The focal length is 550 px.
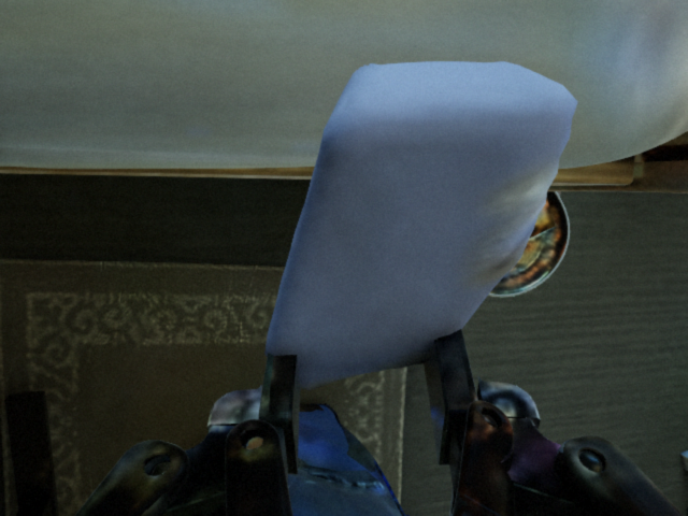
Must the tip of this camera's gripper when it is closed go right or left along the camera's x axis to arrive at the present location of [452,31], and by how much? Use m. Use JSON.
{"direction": "right", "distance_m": 0.043}

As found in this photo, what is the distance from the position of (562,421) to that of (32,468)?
1.393 meters

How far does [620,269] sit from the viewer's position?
5.398 feet

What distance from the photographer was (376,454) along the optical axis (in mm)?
1485

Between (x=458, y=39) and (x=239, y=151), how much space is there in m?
0.118

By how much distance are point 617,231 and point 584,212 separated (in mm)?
133

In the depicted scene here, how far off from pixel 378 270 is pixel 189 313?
124.6 centimetres

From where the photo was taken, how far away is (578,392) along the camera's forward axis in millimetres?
1656

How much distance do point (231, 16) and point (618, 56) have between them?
19.1 cm

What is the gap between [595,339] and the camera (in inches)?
64.93

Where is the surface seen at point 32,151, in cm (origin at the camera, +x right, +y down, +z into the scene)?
(-17.6, -6.0, 31.3)

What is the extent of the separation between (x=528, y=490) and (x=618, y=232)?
170.4 cm

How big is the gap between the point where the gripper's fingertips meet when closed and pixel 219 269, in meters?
1.192

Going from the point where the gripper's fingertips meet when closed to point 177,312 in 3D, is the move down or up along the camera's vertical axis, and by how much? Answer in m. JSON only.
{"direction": "down", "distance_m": 0.106}

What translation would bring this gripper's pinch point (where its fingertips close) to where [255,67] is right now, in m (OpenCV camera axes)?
(-0.043, -0.102, 0.078)

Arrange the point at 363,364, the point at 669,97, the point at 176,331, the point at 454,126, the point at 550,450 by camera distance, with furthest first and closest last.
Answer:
the point at 176,331 → the point at 669,97 → the point at 363,364 → the point at 550,450 → the point at 454,126

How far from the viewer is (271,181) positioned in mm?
1326

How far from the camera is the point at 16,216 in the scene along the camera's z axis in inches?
46.59

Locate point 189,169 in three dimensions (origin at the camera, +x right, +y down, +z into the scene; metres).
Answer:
(-0.106, -0.061, 0.379)

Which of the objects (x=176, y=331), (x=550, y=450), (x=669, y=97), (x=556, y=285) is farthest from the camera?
(x=556, y=285)

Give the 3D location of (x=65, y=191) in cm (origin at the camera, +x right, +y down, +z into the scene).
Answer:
(-60.6, -14.4, 120.4)

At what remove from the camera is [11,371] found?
121.1 centimetres

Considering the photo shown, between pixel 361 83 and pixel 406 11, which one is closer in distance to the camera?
pixel 361 83

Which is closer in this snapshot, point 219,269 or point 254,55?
point 254,55

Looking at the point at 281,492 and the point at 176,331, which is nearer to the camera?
the point at 281,492

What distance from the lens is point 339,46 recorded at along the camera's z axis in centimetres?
24.0

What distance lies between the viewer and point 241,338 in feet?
4.411
